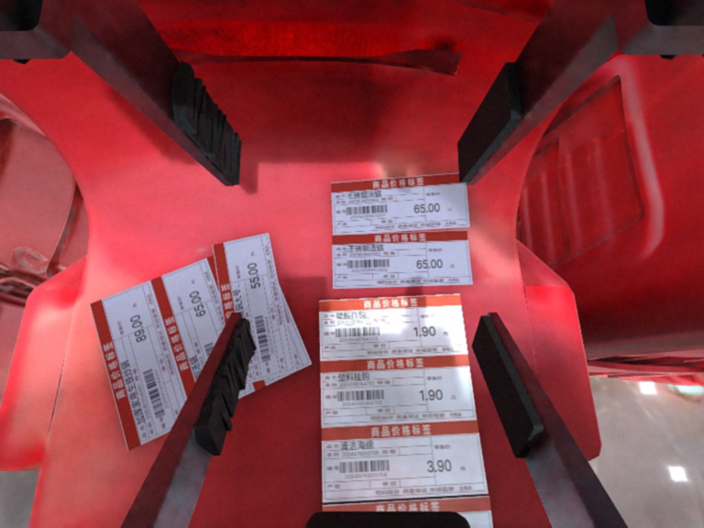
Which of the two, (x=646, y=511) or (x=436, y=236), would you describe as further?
(x=646, y=511)

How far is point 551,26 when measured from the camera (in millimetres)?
79

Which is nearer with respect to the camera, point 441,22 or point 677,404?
point 441,22

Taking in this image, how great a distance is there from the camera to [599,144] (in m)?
0.285

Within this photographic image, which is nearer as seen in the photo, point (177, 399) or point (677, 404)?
point (177, 399)

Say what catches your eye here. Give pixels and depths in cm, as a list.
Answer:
- white label (403,265): 21.8 cm

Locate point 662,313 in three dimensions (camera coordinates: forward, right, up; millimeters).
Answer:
(229, 220, -35)

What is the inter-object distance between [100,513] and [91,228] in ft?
0.558

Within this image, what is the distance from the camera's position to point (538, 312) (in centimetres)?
21.1

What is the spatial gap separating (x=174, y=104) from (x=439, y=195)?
0.554 feet

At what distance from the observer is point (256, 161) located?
0.765 feet

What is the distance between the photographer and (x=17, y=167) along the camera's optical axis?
0.840 feet

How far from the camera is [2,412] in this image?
0.629 ft

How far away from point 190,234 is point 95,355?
9.4 centimetres

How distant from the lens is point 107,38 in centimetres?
6.9

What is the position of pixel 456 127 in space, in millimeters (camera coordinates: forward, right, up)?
(209, 68, 88)

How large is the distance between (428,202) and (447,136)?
45 millimetres

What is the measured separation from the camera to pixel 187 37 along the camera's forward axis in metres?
0.167
